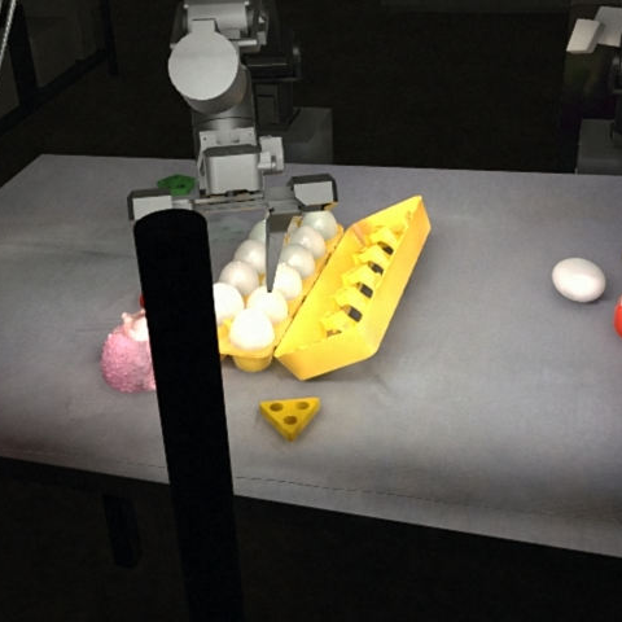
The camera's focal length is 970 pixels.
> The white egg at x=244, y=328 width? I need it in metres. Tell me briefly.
Roughly 0.039 meters.
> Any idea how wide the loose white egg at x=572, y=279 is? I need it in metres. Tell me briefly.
Just about 0.048 meters.
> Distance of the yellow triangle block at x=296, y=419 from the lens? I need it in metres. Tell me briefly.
About 0.821 meters.
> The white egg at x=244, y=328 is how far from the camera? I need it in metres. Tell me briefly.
Roughly 0.874 meters from the viewpoint.
